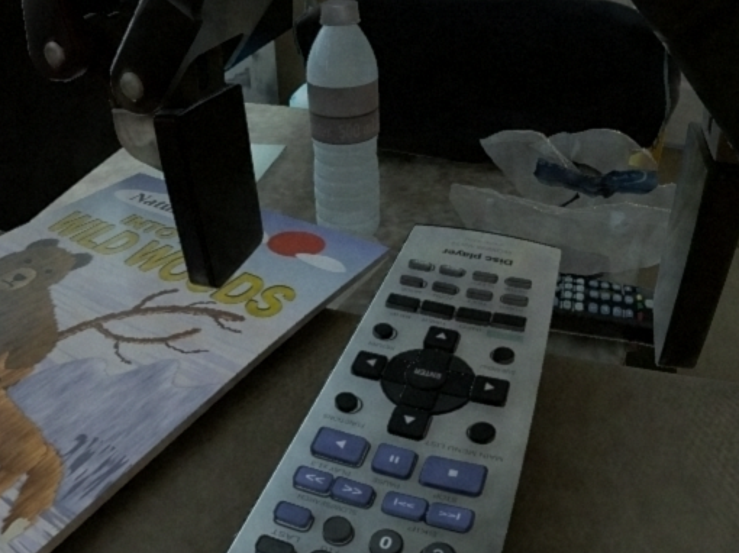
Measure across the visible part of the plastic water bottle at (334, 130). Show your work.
Real span ≈ 5.4 cm
Edges: (310, 131), (379, 129)
Span in pixels = √((379 - 310)² + (131 - 129)²) = 69 px
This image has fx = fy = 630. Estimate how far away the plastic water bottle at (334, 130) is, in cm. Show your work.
Distance from the camera = focal length × real span / span in pixels = 630 × 5.4 / 69 = 49.3 cm
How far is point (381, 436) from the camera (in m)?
0.137
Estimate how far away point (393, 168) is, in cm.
64.9
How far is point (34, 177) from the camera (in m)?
0.359
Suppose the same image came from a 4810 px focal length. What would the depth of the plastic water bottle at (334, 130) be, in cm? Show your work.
Distance from the camera = focal length × real span / span in pixels = 4810 × 5.4 / 69 = 376.4 cm
